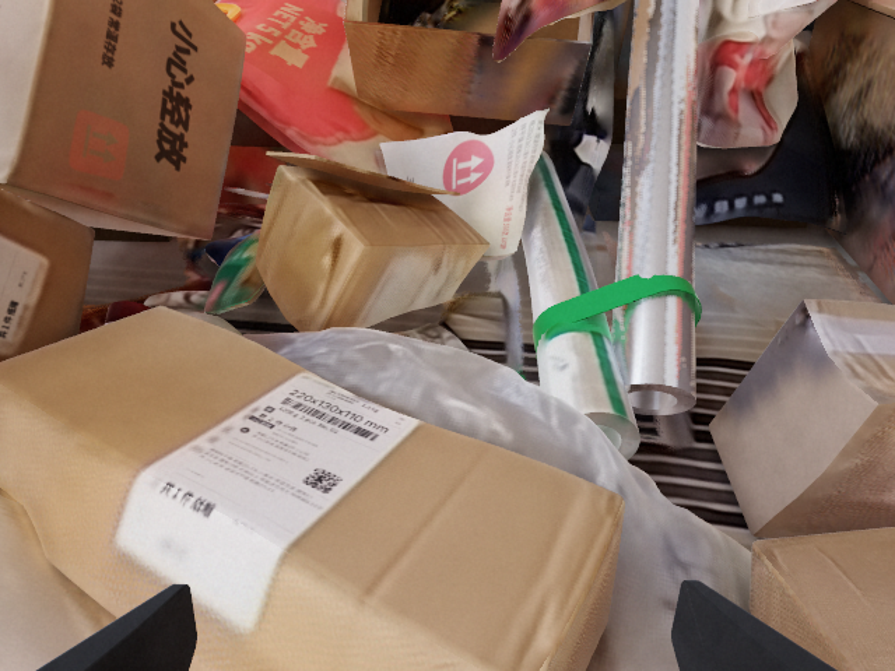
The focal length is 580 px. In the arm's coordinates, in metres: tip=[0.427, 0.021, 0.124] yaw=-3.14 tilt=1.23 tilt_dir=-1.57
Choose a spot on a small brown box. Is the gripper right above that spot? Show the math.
Small brown box: pixel (383, 234)
Going straight down, the gripper lands: below the image
Gap right in the image: about -0.042 m
Gap up in the image: about 0.314 m
Image right, in the arm's axes = (cos(yaw), sin(yaw)) = (cos(-3.14), sin(-3.14)) = (-1.000, -0.002)
Image up, in the arm's axes = (-sin(yaw), cos(yaw)) = (0.002, -1.000)
Move = gap right * image right + gap up * image up = -0.042 * (-1.000, -0.002) + 0.314 * (0.002, -1.000) = (0.043, -0.314) m
Target = tip + move = (0.427, 0.021) + (0.043, -0.314) = (0.470, -0.293) m
Length of the move = sqrt(0.043^2 + (-0.314)^2) = 0.317 m
Lined up (within 0.02 m)? 0.317 >= 0.02, so no
